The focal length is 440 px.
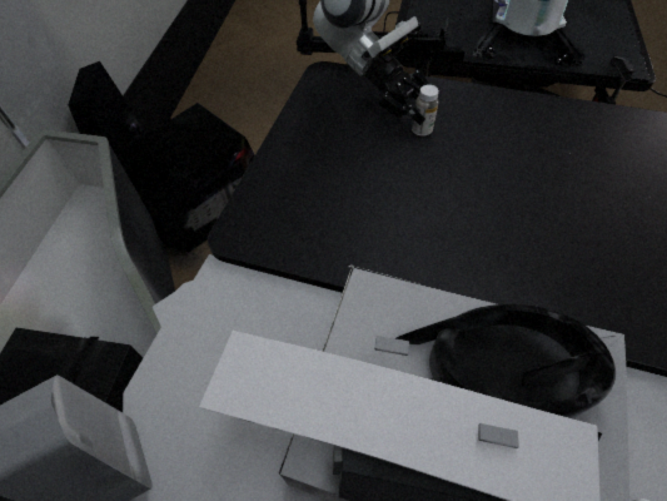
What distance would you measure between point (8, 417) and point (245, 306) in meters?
0.413

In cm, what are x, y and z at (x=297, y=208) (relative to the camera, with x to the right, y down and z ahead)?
(-7.7, -8.9, 93.8)

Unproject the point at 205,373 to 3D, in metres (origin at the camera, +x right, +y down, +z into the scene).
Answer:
(-0.219, 0.211, 0.760)

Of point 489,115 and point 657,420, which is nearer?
point 657,420

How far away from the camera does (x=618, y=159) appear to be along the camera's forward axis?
3.251 feet

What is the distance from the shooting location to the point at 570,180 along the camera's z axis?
37.75 inches

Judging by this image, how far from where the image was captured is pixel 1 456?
45.4cm

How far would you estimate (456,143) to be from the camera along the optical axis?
3.404 ft

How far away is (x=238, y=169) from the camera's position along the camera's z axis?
5.649 ft

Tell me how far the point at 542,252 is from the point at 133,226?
113.0cm

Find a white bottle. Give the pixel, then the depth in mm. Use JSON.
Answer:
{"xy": [424, 109], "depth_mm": 984}

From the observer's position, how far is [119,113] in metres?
1.632

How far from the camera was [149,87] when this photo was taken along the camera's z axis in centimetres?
206.0

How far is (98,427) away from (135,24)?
1903mm

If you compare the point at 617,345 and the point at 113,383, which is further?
the point at 113,383

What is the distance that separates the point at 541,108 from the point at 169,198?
1224mm

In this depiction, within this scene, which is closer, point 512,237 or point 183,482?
point 183,482

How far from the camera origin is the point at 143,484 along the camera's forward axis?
2.024 ft
